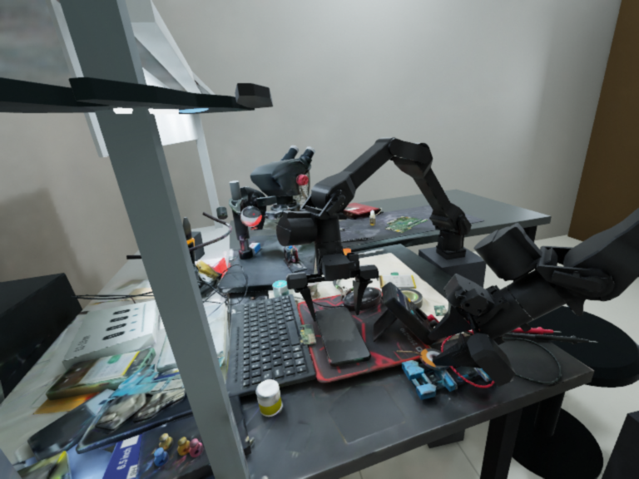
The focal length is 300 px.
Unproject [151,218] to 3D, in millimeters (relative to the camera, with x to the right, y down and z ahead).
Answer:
(-130, -16, 229)

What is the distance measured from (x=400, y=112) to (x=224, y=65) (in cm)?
120.3

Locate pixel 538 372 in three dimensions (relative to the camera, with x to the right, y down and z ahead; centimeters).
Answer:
(36.7, 22.2, 49.7)

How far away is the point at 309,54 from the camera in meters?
1.868

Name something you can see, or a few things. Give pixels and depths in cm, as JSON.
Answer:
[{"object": "black smartphone", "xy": [350, 342], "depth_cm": 56.4}, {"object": "black stereo microscope", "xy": [274, 175], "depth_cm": 90.3}, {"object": "green phone", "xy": [113, 372], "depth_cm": 56.4}, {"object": "black keyboard", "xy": [277, 352], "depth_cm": 56.1}]

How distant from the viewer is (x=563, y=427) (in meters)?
1.123

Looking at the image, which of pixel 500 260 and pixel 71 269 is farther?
pixel 71 269

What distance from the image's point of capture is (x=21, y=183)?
1.083 meters

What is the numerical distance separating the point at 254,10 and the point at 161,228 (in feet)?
6.629

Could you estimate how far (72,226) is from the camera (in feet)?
4.370

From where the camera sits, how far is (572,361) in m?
0.512

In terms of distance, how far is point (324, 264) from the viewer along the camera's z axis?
53.8cm

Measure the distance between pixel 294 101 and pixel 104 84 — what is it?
1.969 meters

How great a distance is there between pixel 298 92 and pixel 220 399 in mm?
1976

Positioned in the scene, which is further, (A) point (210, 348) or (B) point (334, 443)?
(B) point (334, 443)

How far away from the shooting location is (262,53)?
5.954 ft

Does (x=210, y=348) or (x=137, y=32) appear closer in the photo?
(x=210, y=348)

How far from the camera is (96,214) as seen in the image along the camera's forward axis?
60.26 inches
